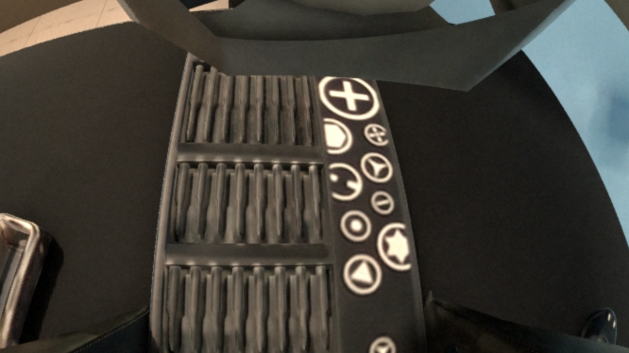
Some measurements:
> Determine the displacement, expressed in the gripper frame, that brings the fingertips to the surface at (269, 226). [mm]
8 to the left; 26 up; 20 forward
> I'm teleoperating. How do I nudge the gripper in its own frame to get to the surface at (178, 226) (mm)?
38 to the left; 29 up; 13 forward
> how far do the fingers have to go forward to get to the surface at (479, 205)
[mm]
60
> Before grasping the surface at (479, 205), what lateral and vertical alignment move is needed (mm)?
102 to the right; 22 up
